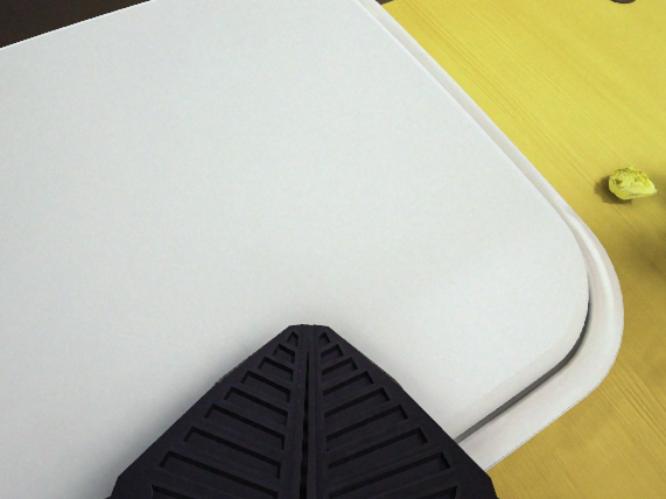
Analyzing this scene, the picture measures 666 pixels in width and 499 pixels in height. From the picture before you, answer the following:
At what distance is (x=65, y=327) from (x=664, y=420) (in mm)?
493

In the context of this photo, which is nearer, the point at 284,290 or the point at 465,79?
the point at 284,290

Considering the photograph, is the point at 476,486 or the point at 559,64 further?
the point at 559,64

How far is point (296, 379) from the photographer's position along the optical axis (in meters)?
0.075

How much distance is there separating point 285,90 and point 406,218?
6.6 cm

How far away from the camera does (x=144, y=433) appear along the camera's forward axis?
0.318 ft

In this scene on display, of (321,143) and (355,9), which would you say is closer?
(321,143)

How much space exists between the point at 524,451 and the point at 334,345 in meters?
0.375

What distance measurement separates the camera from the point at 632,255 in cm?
46.8

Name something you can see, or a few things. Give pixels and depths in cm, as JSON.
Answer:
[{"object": "yellow crumpled paper", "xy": [624, 188], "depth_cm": 47.8}]

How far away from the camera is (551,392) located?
0.374 feet

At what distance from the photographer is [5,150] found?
5.20 inches

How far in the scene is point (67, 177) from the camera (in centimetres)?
12.8

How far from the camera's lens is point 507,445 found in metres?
0.108

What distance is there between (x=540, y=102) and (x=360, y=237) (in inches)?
21.71

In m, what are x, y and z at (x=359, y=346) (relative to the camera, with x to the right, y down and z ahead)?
(0.007, 0.026, 0.109)

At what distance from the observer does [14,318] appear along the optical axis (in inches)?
4.24

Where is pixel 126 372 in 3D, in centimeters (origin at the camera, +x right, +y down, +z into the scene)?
(-5.3, 3.1, 10.3)
